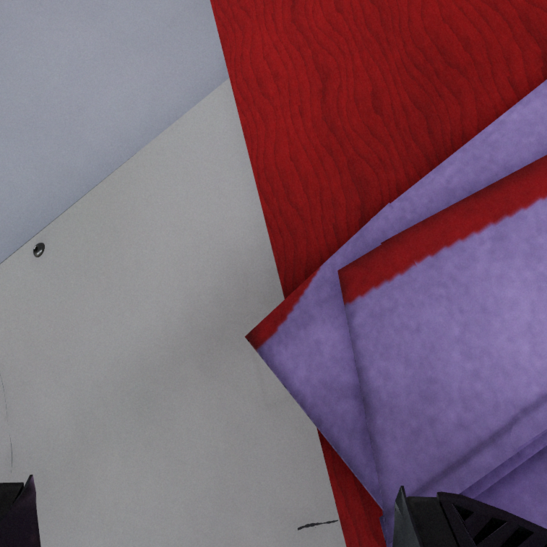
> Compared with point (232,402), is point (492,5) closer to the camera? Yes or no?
yes
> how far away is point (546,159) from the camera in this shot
about 19.0 cm
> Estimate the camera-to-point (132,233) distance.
about 50.0 cm
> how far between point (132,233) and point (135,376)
about 11.4 cm
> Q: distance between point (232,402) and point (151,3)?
about 26.3 cm
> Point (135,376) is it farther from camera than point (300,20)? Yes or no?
yes
